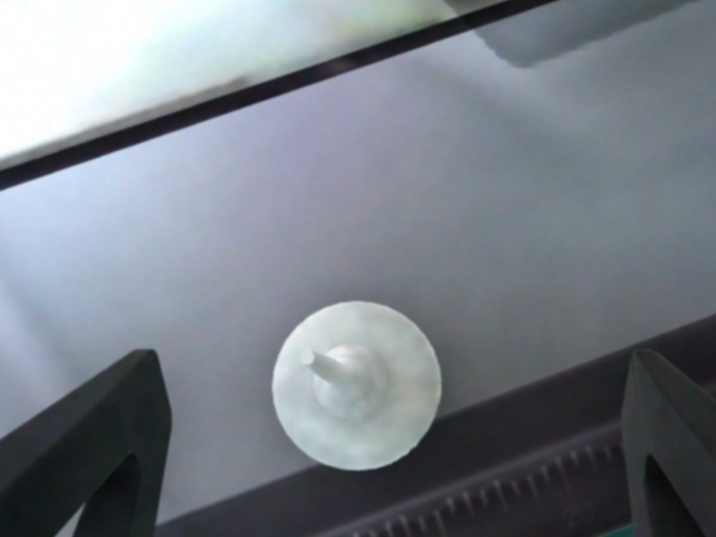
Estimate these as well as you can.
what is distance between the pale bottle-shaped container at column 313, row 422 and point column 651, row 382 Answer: A straight line from the pale bottle-shaped container at column 313, row 422 to point column 651, row 382 would be 4.5 centimetres long.
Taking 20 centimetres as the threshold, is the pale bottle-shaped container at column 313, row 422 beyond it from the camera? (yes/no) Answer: no
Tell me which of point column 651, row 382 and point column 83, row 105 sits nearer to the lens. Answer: Comparing point column 651, row 382 and point column 83, row 105, the smaller distance from the camera belongs to point column 651, row 382.
